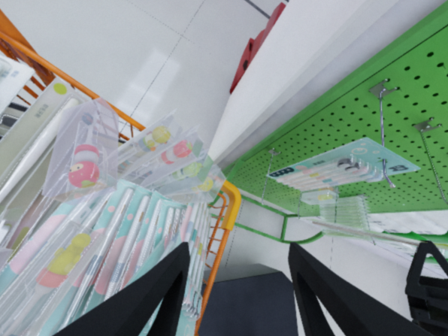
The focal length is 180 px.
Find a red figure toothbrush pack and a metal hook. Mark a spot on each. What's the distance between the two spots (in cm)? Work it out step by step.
Red figure toothbrush pack: at (92, 153), depth ≈ 18.0 cm
Metal hook: at (421, 126), depth ≈ 34.5 cm
Gap across the image ≈ 50.6 cm
Depth gap = 34.5 − 18.0 = 16.5 cm
Total distance = √(gap across the image² + depth gap²) = √(50.6² + 16.5²) = 53.2 cm
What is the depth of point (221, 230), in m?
1.067
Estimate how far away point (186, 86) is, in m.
1.205
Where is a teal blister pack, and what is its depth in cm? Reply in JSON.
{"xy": [332, 164], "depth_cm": 29.9}
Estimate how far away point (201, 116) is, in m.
1.193
